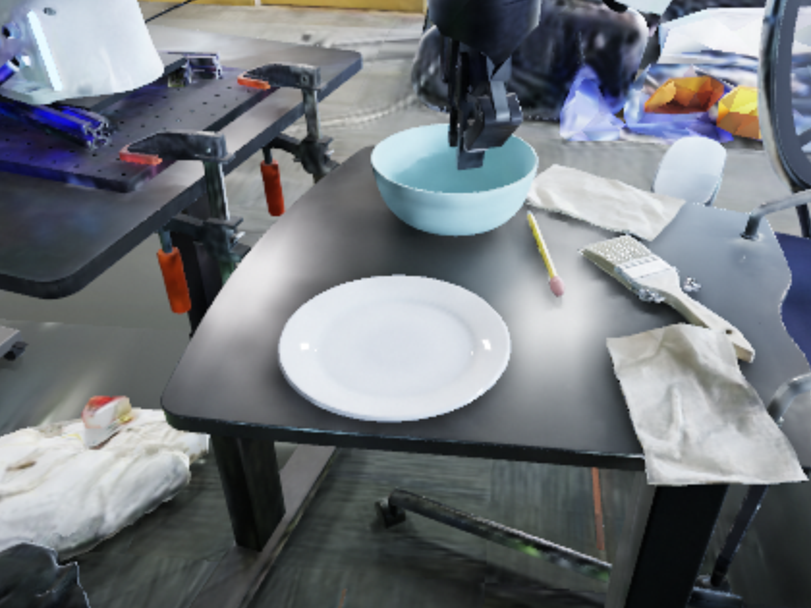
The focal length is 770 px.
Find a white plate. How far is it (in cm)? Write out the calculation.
Location: (419, 329)
Opposite edges: (278, 348), (509, 348)
Size in the image = 509 - 278 = 231 px
True size: about 18.7 cm
Distance from the camera = focal length * true size / size in the image = 770 * 18.7 / 231 = 62.3 cm
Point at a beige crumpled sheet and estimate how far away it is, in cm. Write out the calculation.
Location: (684, 421)
Opposite edges: (635, 430), (758, 393)
Size in the image = sqrt((758 - 635)^2 + (430 - 393)^2) = 128 px
True size: about 10.0 cm
Distance from the camera = focal length * true size / size in the image = 770 * 10.0 / 128 = 60.2 cm
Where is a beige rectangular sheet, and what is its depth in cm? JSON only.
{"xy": [640, 215], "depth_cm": 82.7}
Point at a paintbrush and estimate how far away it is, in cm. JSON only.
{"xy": [659, 284], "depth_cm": 70.5}
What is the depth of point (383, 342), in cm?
64.4
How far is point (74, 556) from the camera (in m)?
1.292
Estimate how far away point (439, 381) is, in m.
0.606
